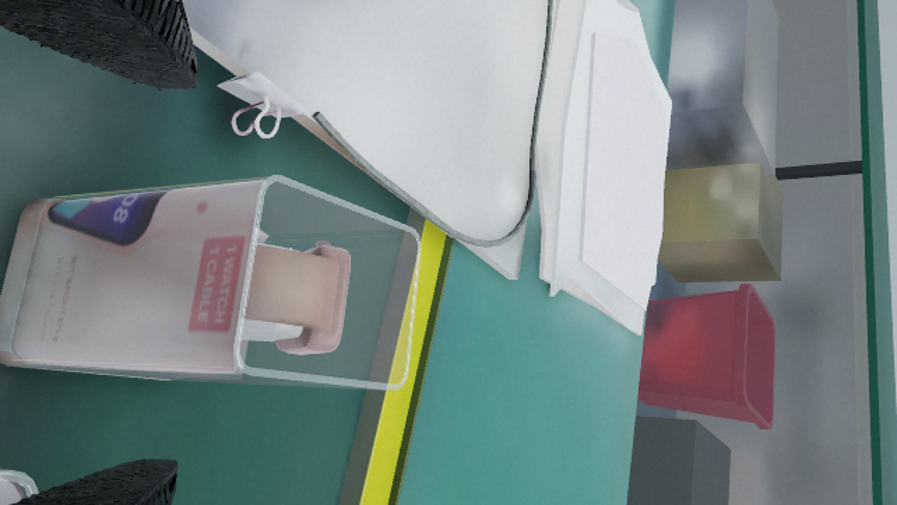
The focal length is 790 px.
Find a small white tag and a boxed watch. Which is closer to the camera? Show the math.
Small white tag: pixel (250, 87), depth ≈ 38.6 cm
Boxed watch: pixel (139, 255), depth ≈ 26.7 cm
Depths: 26.7 < 38.6
Closer to the camera: boxed watch
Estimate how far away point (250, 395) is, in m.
0.40
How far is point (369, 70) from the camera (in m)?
0.47
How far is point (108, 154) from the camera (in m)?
0.35
